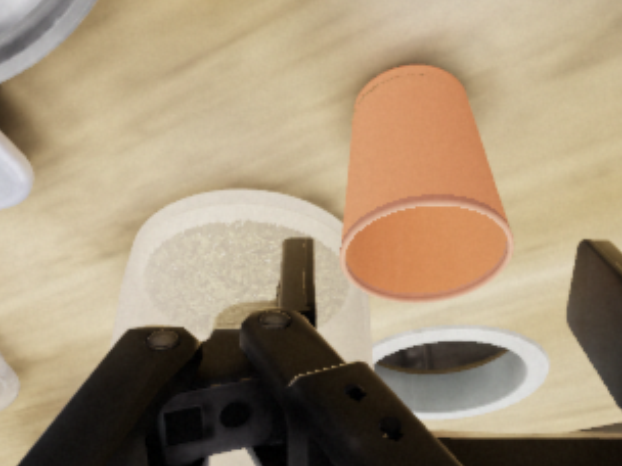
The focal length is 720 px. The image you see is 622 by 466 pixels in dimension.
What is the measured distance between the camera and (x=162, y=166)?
222 mm

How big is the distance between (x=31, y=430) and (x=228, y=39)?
0.946 ft

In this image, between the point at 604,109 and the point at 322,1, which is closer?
the point at 322,1

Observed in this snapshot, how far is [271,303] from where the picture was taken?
137mm

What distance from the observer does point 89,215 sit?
0.24m

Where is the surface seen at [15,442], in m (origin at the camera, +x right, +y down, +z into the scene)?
(-0.170, 0.120, 0.401)

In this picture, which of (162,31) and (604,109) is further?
(604,109)

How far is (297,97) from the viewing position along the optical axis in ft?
0.66

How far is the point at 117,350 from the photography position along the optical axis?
11.2 centimetres

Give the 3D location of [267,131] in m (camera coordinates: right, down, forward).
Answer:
(-0.013, -0.029, 0.211)

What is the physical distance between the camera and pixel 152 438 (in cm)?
11.6

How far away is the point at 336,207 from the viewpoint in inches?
9.37

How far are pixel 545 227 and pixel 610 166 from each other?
0.106ft

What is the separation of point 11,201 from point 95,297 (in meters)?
0.08

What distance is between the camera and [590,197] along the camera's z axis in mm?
235

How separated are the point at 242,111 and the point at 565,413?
10.14 inches

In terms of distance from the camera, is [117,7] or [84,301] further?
[84,301]
